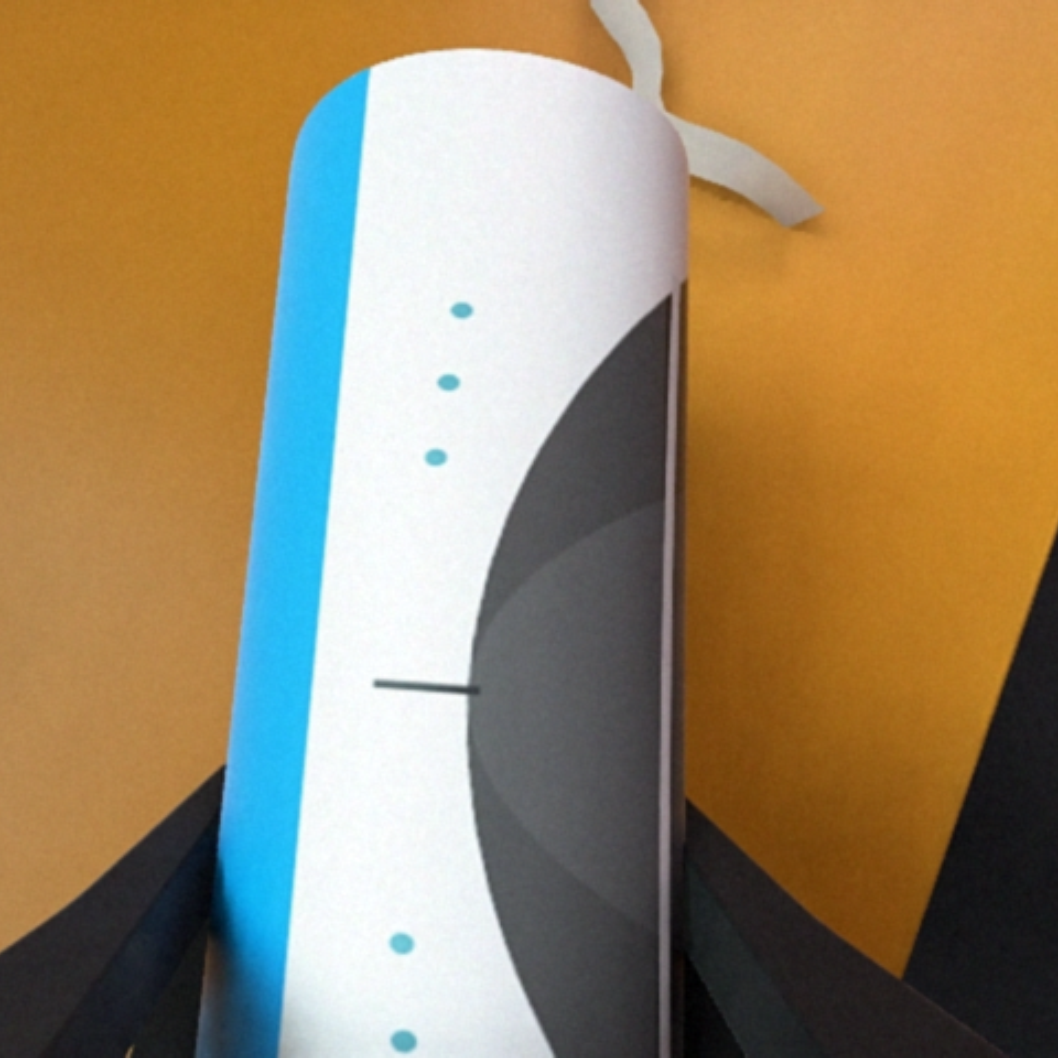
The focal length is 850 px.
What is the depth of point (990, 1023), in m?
0.420
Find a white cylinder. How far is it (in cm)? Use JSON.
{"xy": [448, 580], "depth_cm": 7.2}
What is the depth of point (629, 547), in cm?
7.8
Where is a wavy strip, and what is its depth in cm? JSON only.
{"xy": [719, 166], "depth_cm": 17.7}
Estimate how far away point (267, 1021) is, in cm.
7.0
